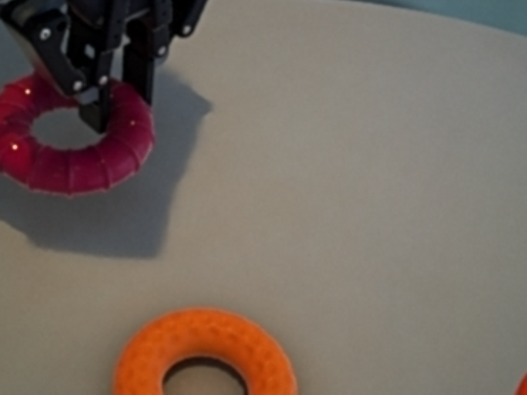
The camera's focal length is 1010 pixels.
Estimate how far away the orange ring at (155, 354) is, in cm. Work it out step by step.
Physical size ~ 7.8 cm
Opposite edges: (122, 351), (282, 351)
Size in pixels = 282 - 122 = 160 px
Distance from the camera = focal length * physical size / size in pixels = 1010 * 7.8 / 160 = 49.2 cm
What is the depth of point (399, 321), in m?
0.54
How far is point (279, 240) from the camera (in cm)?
57.9
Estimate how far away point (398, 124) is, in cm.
66.0
